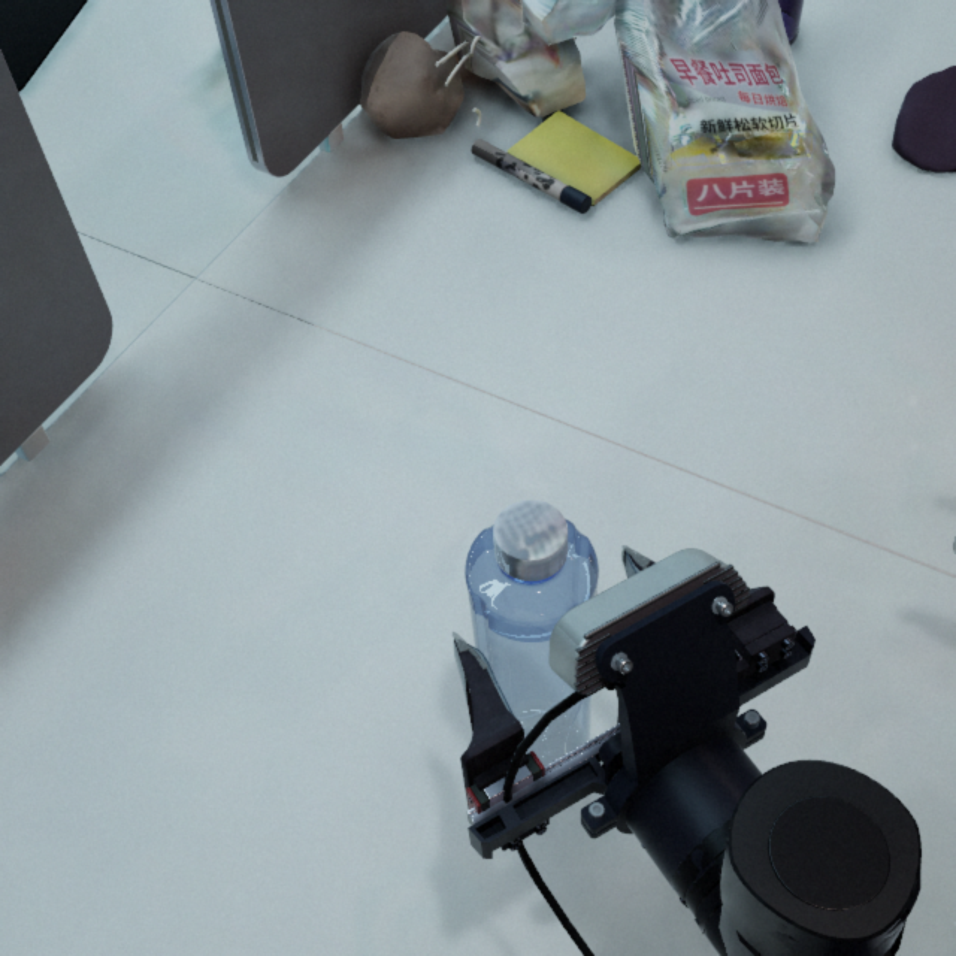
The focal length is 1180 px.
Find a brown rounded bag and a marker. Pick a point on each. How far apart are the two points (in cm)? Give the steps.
Brown rounded bag: pixel (414, 103), depth ≈ 104.8 cm
Marker: pixel (581, 199), depth ≈ 99.2 cm
Difference in the image plane ≈ 17.4 cm
Depth difference = 104.8 - 99.2 = 5.6 cm
Straight-line distance = √(difference in the image plane² + depth difference²) = √(17.4² + 5.6²) = 18.3 cm
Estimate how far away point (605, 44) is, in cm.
115.4
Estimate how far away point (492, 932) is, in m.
0.650
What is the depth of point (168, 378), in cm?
91.6
